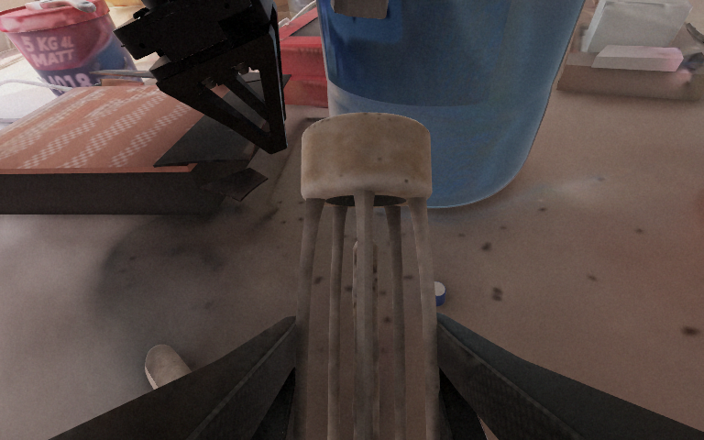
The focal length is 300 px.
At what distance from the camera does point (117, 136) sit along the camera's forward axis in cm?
41.3

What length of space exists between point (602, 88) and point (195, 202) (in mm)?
710

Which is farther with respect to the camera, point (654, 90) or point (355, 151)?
point (654, 90)

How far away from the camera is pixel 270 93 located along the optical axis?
18.5 cm

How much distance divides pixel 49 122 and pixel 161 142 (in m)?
0.232

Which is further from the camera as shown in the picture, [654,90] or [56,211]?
[654,90]

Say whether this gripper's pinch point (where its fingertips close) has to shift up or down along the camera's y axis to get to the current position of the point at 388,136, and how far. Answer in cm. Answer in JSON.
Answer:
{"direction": "up", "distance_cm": 5.2}

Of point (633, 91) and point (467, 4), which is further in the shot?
point (633, 91)

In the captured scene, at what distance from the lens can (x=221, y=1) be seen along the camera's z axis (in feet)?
0.448

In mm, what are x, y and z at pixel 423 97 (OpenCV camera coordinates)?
(63, -108, 269)

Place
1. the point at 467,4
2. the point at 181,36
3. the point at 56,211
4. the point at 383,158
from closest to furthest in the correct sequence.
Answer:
the point at 383,158 < the point at 181,36 < the point at 467,4 < the point at 56,211

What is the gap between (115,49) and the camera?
635mm

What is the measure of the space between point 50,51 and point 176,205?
18.74 inches

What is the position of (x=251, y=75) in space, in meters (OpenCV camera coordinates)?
(-0.167, -0.240, 0.507)

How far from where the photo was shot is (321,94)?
1.950ft

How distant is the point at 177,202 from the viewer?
15.51 inches

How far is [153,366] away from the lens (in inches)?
9.22

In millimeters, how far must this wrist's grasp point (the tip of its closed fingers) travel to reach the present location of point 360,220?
39

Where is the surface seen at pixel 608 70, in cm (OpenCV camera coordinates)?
(44.9, -26.3, 53.4)

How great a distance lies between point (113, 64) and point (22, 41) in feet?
0.428

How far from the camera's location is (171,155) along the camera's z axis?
0.348 meters

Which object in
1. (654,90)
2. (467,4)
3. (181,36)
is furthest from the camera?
(654,90)

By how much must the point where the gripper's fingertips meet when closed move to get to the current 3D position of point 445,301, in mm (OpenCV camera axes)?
(85, 44, 200)

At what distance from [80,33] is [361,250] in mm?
808

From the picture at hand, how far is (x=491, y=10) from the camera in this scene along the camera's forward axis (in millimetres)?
220

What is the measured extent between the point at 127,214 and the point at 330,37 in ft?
1.168

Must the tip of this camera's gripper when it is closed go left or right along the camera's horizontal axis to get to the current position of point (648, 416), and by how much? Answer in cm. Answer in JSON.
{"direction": "right", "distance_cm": 3.1}
